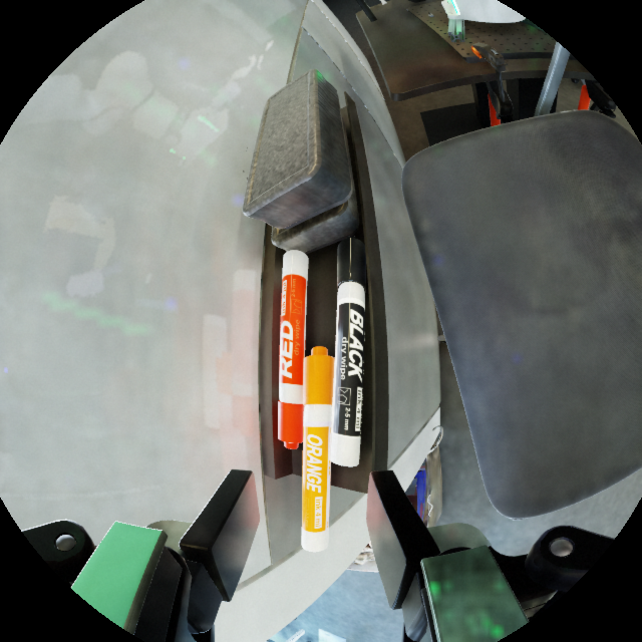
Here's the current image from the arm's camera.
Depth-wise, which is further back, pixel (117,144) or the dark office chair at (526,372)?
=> The dark office chair at (526,372).
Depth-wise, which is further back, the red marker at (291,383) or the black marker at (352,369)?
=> The red marker.
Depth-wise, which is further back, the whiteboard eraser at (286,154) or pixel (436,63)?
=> Pixel (436,63).
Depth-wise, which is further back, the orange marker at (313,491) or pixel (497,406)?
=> Pixel (497,406).
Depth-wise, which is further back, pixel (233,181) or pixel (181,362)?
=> Pixel (233,181).
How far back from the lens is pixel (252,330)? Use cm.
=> 15.6 cm.
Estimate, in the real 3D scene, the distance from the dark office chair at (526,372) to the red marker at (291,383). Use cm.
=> 22.1 cm.
